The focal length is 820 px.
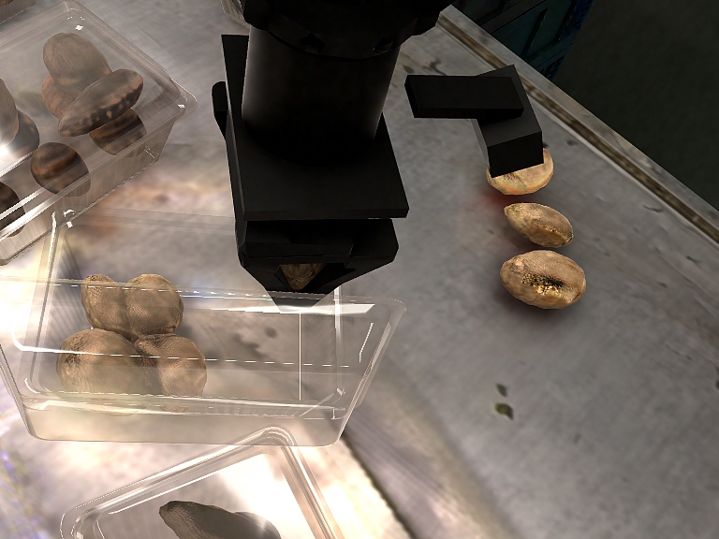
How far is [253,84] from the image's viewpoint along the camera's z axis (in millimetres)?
314

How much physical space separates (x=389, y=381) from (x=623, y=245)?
0.211 meters

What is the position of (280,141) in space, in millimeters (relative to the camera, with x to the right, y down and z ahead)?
(-31, -50, 322)

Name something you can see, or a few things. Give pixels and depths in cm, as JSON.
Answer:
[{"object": "root vegetable", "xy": [550, 224], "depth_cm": 54.5}]

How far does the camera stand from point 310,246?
332 mm

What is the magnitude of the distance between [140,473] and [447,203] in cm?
27.4

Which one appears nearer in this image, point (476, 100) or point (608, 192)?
point (476, 100)

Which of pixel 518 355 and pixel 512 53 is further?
pixel 512 53

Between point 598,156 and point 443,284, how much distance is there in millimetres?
185

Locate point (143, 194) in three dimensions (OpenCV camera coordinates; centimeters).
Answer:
(-14.0, -4.9, 53.3)

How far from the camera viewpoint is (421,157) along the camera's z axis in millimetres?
596

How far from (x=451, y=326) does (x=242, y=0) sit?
0.294 metres

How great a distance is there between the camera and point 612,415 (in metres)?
0.508

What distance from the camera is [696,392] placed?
52.9 centimetres

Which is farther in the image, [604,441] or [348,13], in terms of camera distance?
[604,441]

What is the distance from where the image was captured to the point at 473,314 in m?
0.530

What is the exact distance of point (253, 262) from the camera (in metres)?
0.333

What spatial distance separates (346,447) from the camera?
1.523 feet
